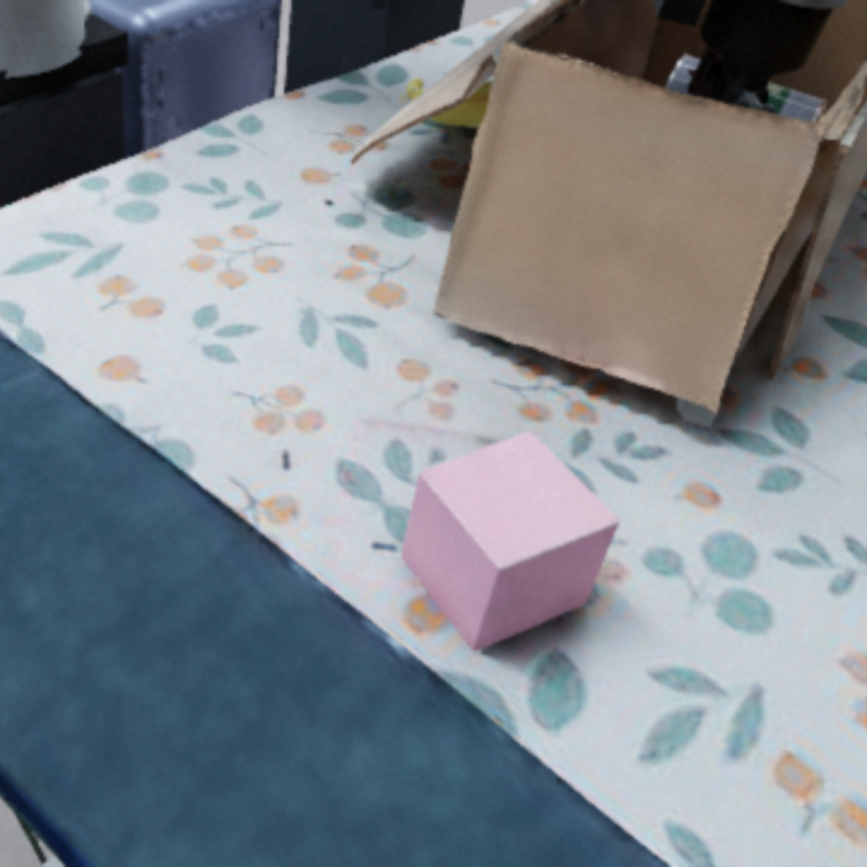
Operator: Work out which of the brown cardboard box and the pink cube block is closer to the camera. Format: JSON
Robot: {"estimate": "pink cube block"}
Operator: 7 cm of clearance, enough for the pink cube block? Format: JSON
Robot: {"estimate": false}
